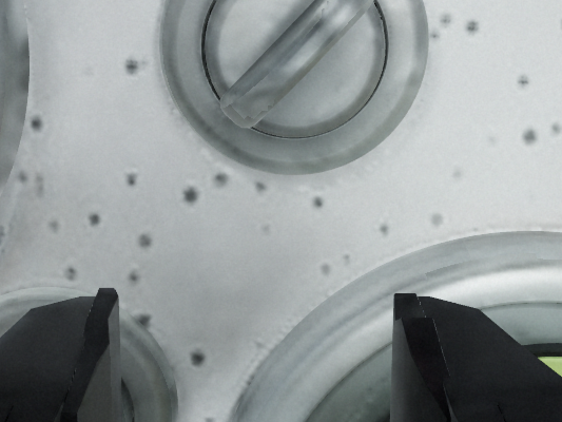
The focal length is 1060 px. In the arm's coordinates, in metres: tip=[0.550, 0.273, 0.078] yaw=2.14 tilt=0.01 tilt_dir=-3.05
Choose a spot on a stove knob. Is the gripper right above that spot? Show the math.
Stove knob: pixel (326, 55)
Where the gripper would land: (254, 224)
Offset right in the image: about 0.015 m
Offset up in the image: about 0.038 m
Image right, in the arm's axes = (cos(yaw), sin(yaw)) = (cos(2.14), sin(2.14)) = (-0.539, 0.842)
Image up, in the arm's axes = (-sin(yaw), cos(yaw)) = (-0.842, -0.539)
Move = offset right * image right + offset up * image up = 0.015 * (-0.539, 0.842) + 0.038 * (-0.842, -0.539) = (-0.040, -0.008) m
Target = tip + move = (0.550, 0.273) + (-0.040, -0.008) = (0.510, 0.265) m
Distance to move = sqrt((-0.040)^2 + (-0.008)^2) = 0.041 m
Lined up (within 0.02 m)? 0.041 >= 0.02, so no
